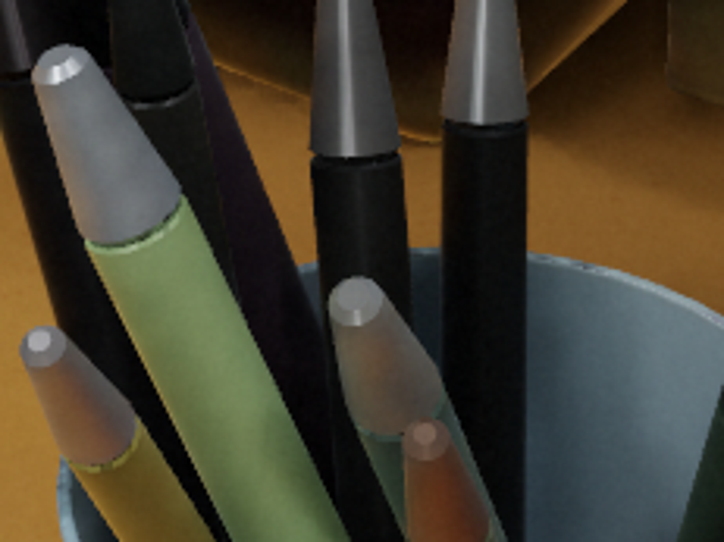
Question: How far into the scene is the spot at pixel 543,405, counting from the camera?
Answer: around 49.8 cm

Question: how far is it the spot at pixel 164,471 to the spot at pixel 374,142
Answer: around 6.0 cm

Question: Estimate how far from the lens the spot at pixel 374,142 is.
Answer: around 45.6 cm

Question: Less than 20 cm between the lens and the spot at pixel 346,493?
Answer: no

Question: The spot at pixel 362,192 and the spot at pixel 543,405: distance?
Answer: around 5.0 cm

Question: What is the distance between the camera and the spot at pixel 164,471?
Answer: around 40.7 cm

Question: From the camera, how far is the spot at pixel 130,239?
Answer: around 42.3 cm

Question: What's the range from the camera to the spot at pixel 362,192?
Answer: around 45.7 cm

